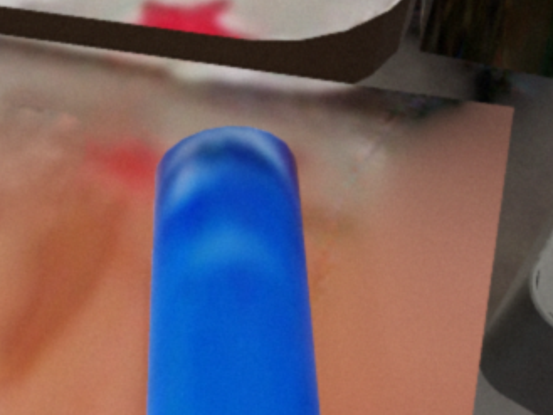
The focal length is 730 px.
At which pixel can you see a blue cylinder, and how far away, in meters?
[219, 279], 0.116 meters

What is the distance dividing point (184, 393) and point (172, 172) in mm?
42

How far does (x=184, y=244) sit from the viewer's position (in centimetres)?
12.1

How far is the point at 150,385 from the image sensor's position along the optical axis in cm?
11.5

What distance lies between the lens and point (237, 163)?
0.13 meters

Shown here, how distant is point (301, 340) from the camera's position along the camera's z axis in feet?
0.38

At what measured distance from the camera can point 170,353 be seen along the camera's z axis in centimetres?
11.3

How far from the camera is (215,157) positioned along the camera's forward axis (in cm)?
12.8

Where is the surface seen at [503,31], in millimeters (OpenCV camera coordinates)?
(337, -264, 1127)

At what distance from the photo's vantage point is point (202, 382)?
107mm

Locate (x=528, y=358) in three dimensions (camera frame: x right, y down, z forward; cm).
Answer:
(25.3, 15.3, 76.0)

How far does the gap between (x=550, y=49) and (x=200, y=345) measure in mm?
1135

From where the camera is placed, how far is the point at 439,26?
115.1 centimetres
